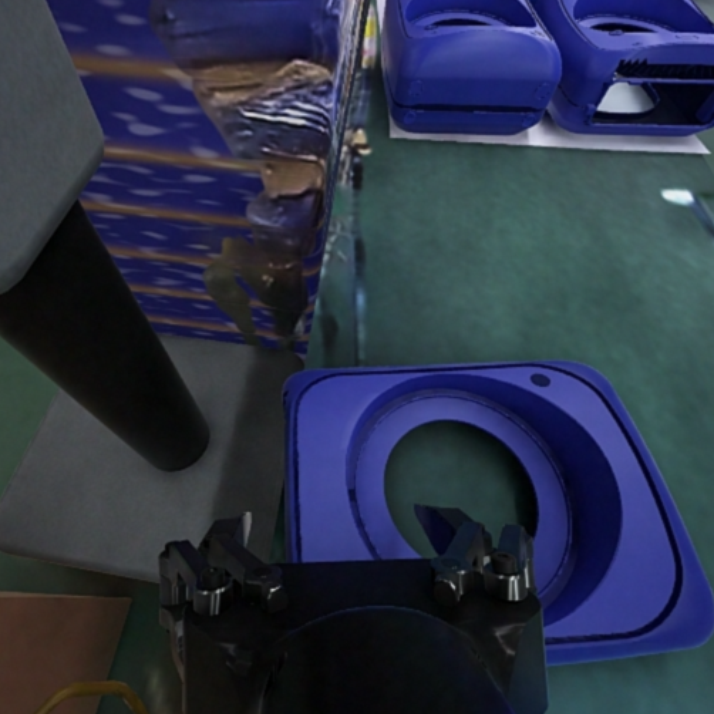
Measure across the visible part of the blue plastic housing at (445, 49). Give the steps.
True size ~ 18.9 cm
Edge pixels: (381, 49), (558, 49)
Size in the image = 558 - 381 = 177 px
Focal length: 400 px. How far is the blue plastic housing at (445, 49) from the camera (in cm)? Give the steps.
Distance from the camera = focal length * true size / size in the image = 400 * 18.9 / 177 = 42.7 cm
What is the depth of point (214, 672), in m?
0.093
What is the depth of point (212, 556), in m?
0.138
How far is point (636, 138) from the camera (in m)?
0.458
